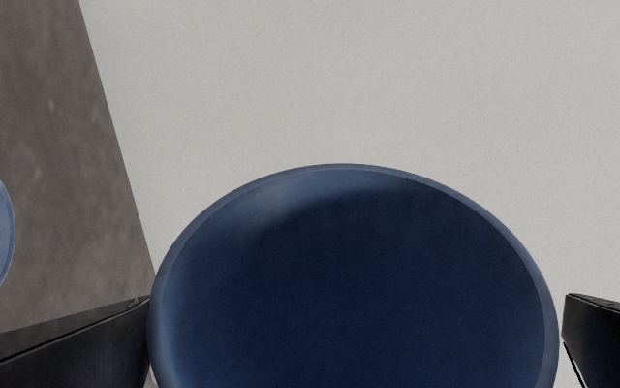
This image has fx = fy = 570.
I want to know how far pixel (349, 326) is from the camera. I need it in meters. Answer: 0.183 m from the camera.
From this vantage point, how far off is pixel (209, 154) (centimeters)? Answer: 73.8 cm from the camera.
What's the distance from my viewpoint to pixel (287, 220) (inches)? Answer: Depth: 6.0 in.
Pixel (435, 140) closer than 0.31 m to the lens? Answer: no
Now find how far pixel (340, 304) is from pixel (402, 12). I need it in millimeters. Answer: Close to 497 mm.
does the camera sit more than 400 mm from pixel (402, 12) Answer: yes
